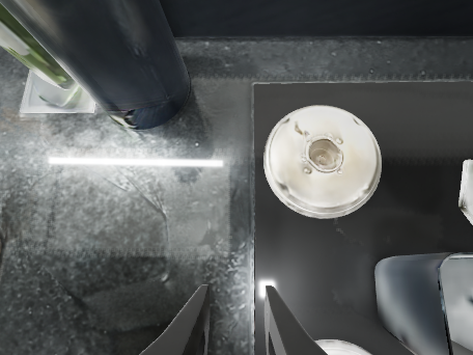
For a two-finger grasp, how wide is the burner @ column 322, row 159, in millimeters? 131mm
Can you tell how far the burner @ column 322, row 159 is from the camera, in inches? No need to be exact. 12in
